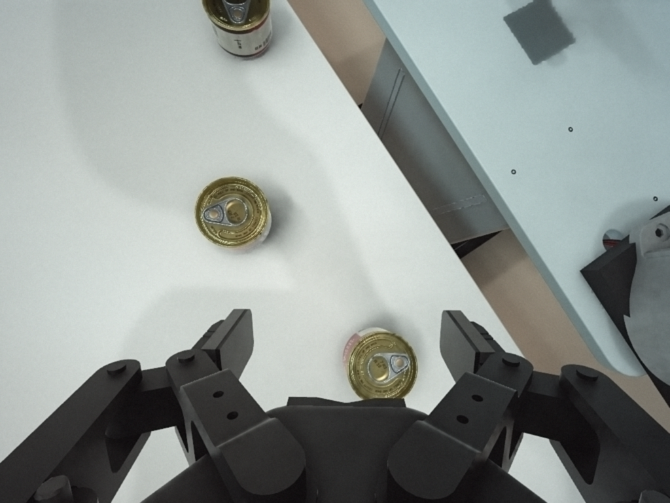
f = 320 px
Query: Is the point at x=555, y=262 or the can at x=240, y=203 the nearer one?
Result: can at x=240, y=203
Query: How do the point at x=476, y=251 and the point at x=534, y=424 compare, which is closer to the camera?
Result: point at x=534, y=424
Query: What is the depth value of the point at x=289, y=44, in metres? A rough figure will do. Leave out the unit.
Result: 0.30
Query: what is distance between the can at x=240, y=203 and the point at x=289, y=44
Report lengths in metres. A rough figure will do. Leave out the unit.
Result: 0.17
Query: distance camera the point at x=55, y=297
Report lengths in metres. A rough figure will do. Leave out the unit.
Result: 0.25
Query: depth from camera for the point at x=38, y=436
Report lengths in metres. A rough figure will do. Leave out the unit.
Result: 0.07
